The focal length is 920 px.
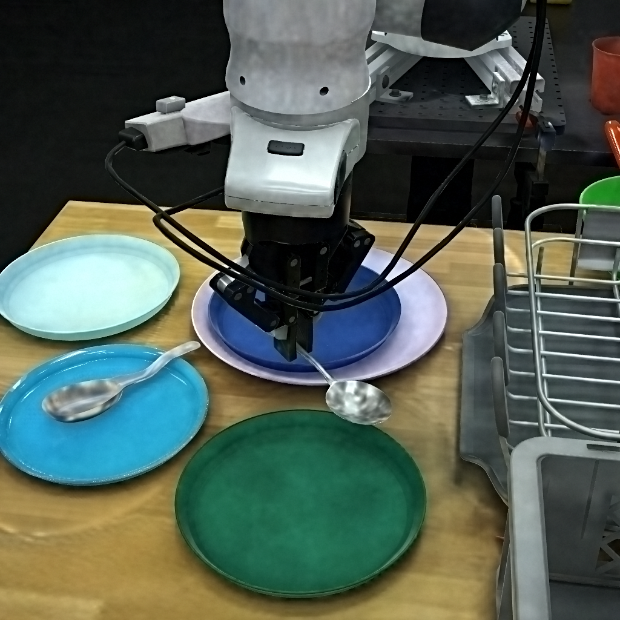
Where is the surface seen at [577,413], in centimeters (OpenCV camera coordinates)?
(21.7, 8.4, 74.1)

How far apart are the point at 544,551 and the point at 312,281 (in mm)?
252

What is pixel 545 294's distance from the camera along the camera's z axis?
83.4 cm

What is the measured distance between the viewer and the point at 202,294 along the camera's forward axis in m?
0.902

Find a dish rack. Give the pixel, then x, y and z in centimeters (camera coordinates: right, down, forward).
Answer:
(525, 372), at (17.3, 5.0, 73.7)

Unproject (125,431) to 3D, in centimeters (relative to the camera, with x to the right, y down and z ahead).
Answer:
(-15.3, 10.1, 76.0)

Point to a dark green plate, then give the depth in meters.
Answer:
(327,537), 0.662 meters

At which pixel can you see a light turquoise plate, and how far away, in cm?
(100, 294), 93.1 cm

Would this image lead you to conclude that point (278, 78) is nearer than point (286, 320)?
Yes

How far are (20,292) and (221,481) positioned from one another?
1.168ft

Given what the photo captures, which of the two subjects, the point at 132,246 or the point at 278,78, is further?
the point at 132,246

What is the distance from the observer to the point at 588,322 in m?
0.845

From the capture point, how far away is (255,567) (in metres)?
0.640

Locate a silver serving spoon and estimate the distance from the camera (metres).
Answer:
[106, 395], 0.797 metres

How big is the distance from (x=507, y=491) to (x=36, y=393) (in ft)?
1.345

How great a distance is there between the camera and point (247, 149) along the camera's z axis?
53.1 centimetres

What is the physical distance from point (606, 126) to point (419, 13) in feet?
1.696

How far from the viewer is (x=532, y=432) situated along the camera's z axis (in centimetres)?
72.6

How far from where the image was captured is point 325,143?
0.534 meters

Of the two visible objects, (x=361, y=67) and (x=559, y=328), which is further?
(x=559, y=328)

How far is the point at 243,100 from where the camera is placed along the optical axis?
53.8 cm
